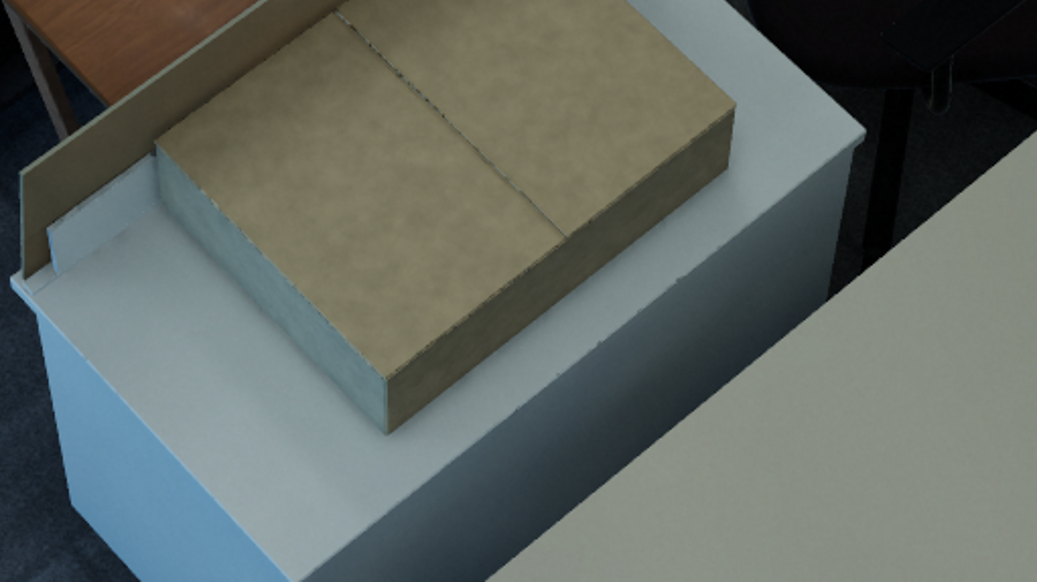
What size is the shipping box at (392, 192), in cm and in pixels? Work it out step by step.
Actual span ≈ 52.0 cm
Edges: (255, 300), (631, 5)
Span in pixels = √((631 − 255)² + (300 − 5)²) = 478 px
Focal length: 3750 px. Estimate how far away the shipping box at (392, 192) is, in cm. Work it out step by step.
Depth = focal length × actual span / span in pixels = 3750 × 52.0 / 478 = 407.9 cm
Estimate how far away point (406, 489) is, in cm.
391.6
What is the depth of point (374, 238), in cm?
392.8
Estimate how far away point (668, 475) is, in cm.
376.5
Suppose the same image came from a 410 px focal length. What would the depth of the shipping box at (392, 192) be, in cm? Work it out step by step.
Depth = focal length × actual span / span in pixels = 410 × 52.0 / 478 = 44.6 cm
